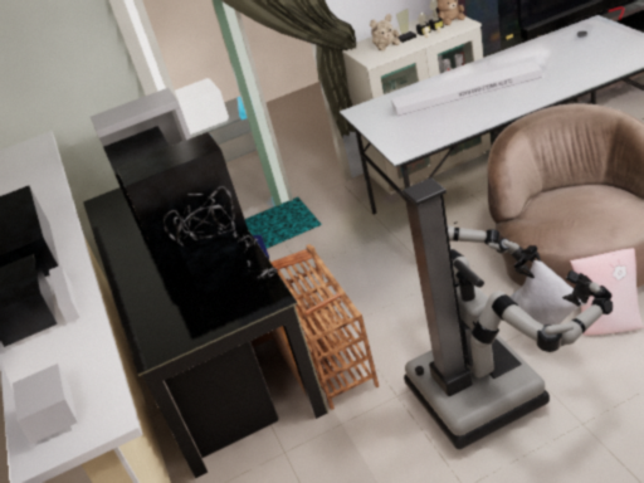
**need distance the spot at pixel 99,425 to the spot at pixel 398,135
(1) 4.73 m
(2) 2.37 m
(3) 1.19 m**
(2) 2.37 m

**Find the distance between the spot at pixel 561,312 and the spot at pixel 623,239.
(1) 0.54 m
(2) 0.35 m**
(1) 0.54 m

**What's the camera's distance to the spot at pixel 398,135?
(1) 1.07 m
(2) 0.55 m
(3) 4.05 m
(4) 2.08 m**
(3) 4.05 m

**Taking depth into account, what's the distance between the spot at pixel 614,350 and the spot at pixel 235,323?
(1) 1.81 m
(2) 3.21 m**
(1) 1.81 m

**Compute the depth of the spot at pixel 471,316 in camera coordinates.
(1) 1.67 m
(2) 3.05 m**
(2) 3.05 m

